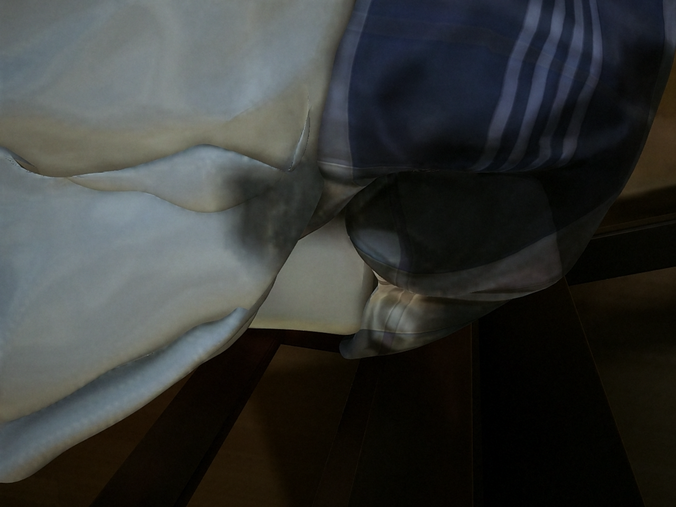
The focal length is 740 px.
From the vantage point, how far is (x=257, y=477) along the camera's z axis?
49.22 inches

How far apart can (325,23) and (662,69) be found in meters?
0.169

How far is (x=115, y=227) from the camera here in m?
0.300

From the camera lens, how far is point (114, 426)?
126.8cm

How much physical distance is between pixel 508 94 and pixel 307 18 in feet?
0.269

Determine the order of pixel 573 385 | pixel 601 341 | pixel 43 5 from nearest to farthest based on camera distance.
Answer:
pixel 43 5
pixel 573 385
pixel 601 341

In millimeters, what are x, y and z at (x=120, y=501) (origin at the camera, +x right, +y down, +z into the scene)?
(-102, 117, 347)

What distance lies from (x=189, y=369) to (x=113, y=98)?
0.381 feet

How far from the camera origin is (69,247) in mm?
303

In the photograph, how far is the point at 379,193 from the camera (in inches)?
14.07

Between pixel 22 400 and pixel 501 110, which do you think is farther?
pixel 22 400

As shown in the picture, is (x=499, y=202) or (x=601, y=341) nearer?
(x=499, y=202)

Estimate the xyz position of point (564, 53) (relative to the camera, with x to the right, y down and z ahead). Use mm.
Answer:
(88, -78, 288)

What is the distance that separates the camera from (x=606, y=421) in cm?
51.8

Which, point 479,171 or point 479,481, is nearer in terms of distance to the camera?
point 479,171

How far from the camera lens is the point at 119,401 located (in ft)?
1.049

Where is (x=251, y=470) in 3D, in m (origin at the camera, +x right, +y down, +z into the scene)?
(-0.146, 0.368, 1.248)

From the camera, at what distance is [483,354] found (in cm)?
66.8

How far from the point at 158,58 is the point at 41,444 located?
7.20 inches

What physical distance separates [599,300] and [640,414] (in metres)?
0.193

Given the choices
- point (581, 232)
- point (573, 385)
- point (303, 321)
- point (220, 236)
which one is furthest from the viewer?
point (573, 385)

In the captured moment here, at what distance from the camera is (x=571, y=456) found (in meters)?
0.491

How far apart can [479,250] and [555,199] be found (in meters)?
0.040
